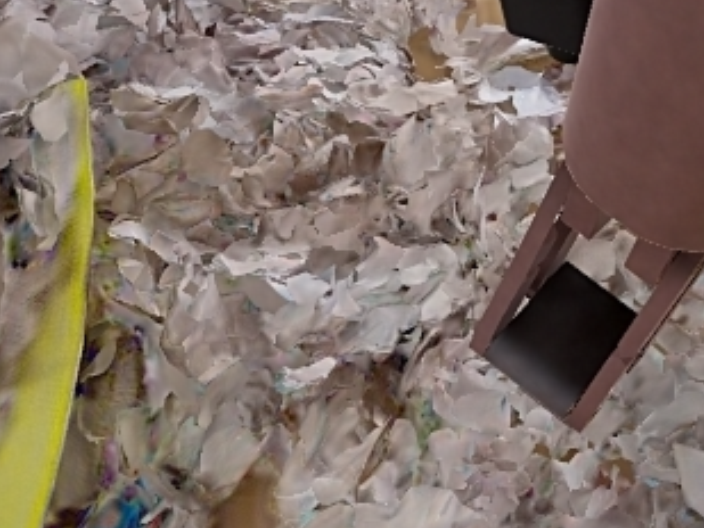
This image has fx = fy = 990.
lens-to-point at (x=345, y=126) distance - 36.3 centimetres.
d(the point at (x=80, y=262), the point at (x=447, y=319)) - 11.1 centimetres.
proximity winner the point at (x=659, y=265) vs the point at (x=447, y=319) - The point at (x=659, y=265).
distant one of the point at (x=698, y=78), the point at (x=80, y=262) - The point at (x=80, y=262).
the point at (x=83, y=180) range from camera - 31.7 centimetres.
range to the point at (x=388, y=105) - 36.2 centimetres.
